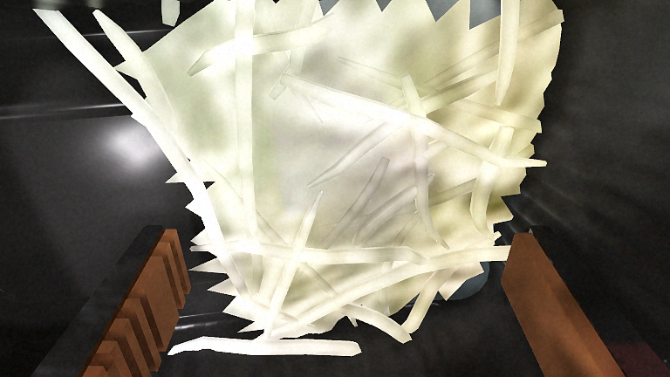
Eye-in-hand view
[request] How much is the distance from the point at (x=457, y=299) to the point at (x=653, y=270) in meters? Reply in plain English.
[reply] About 0.054m apart.
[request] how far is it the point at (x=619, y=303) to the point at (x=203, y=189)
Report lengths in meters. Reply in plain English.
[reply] Around 0.079m.
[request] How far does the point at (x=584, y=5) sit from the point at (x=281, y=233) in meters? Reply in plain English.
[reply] It's about 0.070m.
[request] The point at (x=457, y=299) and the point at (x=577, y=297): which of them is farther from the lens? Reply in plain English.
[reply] The point at (x=457, y=299) is further away.
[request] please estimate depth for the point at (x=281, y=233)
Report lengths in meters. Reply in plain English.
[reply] I'd estimate 0.091m.
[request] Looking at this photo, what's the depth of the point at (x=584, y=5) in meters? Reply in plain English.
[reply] Roughly 0.066m.
